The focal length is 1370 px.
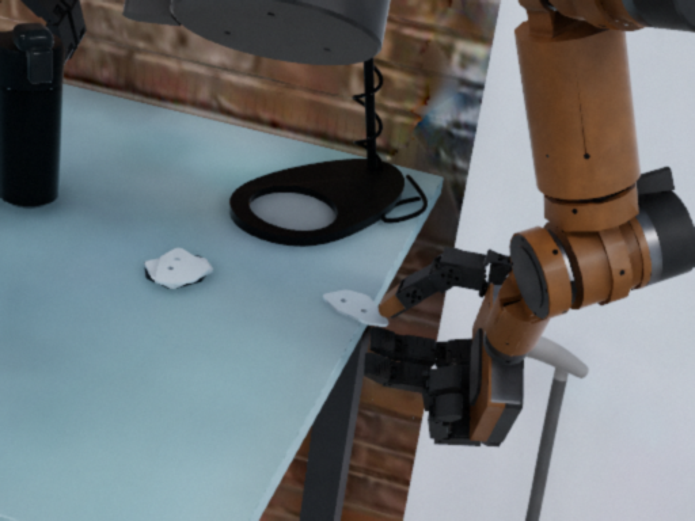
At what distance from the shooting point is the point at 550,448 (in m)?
1.573

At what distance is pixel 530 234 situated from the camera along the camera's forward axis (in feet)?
3.703

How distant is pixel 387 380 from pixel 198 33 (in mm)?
679

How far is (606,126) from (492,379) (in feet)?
1.016

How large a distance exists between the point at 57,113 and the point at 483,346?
0.531 metres

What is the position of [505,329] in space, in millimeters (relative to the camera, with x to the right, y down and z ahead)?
(140, 60, 1209)

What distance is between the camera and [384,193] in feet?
5.389

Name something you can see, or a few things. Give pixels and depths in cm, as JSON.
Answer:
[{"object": "black desk lamp", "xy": [337, 208], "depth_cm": 159.3}, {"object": "walking stick", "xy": [540, 353], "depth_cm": 152.4}]

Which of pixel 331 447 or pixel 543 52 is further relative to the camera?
pixel 331 447

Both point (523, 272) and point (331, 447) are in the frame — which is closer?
point (523, 272)

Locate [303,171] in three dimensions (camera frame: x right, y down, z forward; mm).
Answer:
(-54, -108, 1664)

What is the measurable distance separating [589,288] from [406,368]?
1.145ft

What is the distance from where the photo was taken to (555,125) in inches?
42.16

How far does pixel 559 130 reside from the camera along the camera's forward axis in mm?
1071

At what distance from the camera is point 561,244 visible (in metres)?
1.118

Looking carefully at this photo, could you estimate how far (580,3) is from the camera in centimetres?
98.6

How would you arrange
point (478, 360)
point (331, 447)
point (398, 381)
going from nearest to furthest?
point (478, 360) < point (398, 381) < point (331, 447)

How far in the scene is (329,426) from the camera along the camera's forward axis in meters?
1.881
